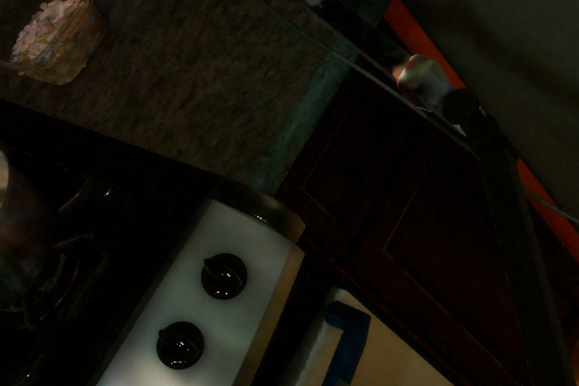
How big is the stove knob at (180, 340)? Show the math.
True size ≈ 4.5 cm
Edge pixels: (180, 322), (180, 369)
Size in the image = 369 - 322 = 47 px
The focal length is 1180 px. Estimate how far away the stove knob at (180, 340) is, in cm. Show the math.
Depth = focal length × true size / size in the image = 1180 × 4.5 / 47 = 113.0 cm
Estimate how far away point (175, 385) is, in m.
1.15
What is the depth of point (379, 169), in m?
1.41
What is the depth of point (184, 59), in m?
1.39
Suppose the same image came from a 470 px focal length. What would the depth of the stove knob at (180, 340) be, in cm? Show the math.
Depth = focal length × true size / size in the image = 470 × 4.5 / 47 = 45.0 cm
